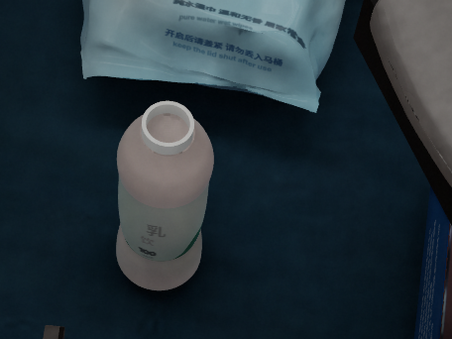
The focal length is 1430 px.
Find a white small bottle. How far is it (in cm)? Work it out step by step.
Pixel: (156, 181)
Endpoints: (117, 195), (207, 196)
Span in pixels = √((207 - 117)² + (196 - 195)²) = 90 px
Real span ≈ 3.5 cm
Distance = focal length · real span / span in pixels = 1430 · 3.5 / 90 = 55.6 cm
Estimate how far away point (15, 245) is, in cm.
61.8
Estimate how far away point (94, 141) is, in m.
0.644
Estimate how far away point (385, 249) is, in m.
0.638
